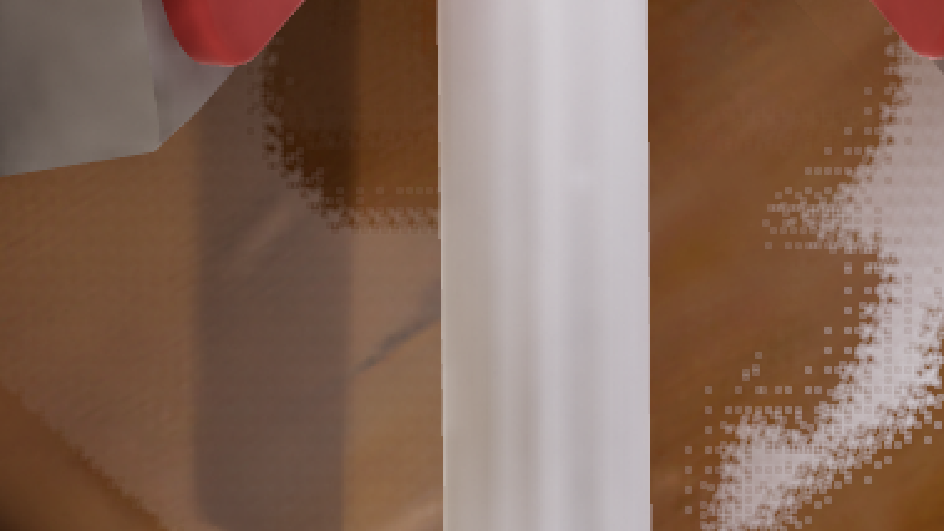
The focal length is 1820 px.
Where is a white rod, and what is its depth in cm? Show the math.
Position in the image: (574, 307)
Edge pixels: (441, 212), (647, 211)
Size in the image = sqrt((647 - 441)^2 + (212 - 211)^2) = 206 px
Physical size ≈ 1.5 cm
Depth = focal length * physical size / size in the image = 1820 * 1.5 / 206 = 13.3 cm
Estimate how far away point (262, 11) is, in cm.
11.9
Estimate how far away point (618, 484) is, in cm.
13.5
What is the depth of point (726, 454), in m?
0.218
